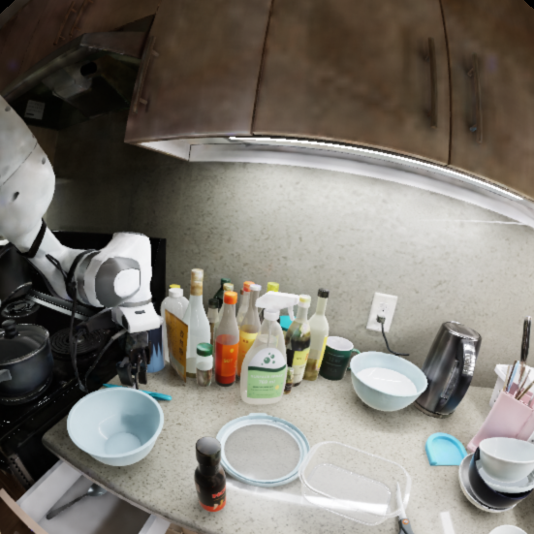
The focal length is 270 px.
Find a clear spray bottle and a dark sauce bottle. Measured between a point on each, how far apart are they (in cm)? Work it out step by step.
Clear spray bottle: pixel (258, 374), depth ~ 58.8 cm
Dark sauce bottle: pixel (216, 486), depth ~ 31.0 cm
Offset in the image plane ~ 10.6 cm
Depth offset = 58.8 - 31.0 = 27.8 cm
Total distance = sqrt(offset in the image plane**2 + depth offset**2) = sqrt(10.6**2 + 27.8**2) = 29.8 cm
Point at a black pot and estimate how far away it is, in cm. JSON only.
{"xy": [12, 343], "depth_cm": 38.7}
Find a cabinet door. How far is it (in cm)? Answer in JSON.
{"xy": [185, 43], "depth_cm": 38.1}
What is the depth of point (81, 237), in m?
0.80
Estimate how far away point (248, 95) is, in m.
0.40
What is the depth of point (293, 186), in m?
0.71
